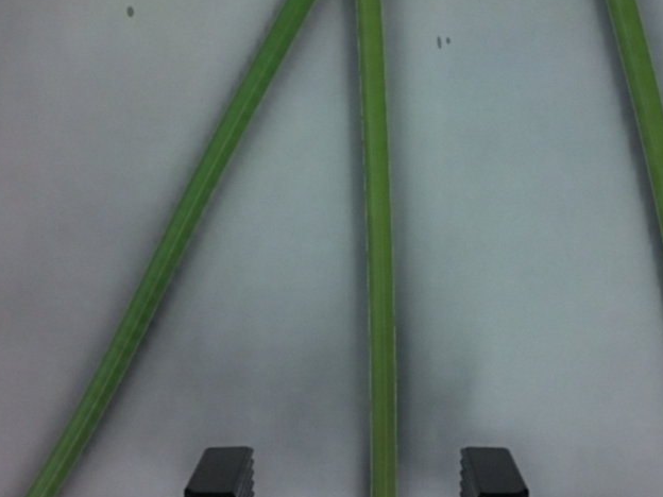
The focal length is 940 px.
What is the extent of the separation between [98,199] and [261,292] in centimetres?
3.7

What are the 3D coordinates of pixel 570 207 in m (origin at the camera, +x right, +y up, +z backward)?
(0.047, 0.008, -0.183)

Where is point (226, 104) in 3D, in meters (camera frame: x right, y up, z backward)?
(-0.021, 0.029, -0.187)

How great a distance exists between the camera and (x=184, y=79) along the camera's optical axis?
187mm

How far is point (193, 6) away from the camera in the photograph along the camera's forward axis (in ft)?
0.617

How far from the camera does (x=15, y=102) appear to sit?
0.189 m

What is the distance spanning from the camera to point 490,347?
0.182 metres

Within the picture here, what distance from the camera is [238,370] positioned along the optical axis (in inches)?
7.25

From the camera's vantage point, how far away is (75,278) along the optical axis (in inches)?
7.34

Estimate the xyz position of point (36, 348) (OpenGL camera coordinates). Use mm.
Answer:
(-58, -20, -186)

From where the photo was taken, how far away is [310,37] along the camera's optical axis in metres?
0.187

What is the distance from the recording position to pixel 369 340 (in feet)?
0.601

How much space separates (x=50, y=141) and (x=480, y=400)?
99 mm

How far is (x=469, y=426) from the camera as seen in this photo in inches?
7.15

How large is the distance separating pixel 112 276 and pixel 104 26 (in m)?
0.050

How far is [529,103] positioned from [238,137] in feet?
0.189

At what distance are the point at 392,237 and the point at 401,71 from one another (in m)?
0.033
